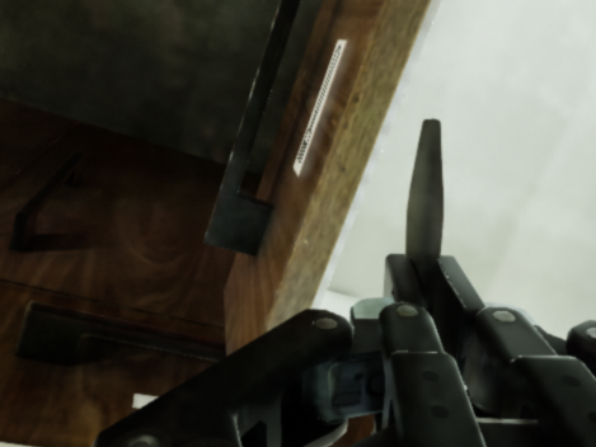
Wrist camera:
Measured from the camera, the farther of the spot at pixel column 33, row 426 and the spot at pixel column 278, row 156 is the spot at pixel column 278, row 156.
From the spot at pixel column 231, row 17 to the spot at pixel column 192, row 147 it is 26 centimeters.
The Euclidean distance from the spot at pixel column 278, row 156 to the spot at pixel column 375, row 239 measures 9 centimeters.
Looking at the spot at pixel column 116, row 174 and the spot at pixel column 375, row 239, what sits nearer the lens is the spot at pixel column 375, row 239.
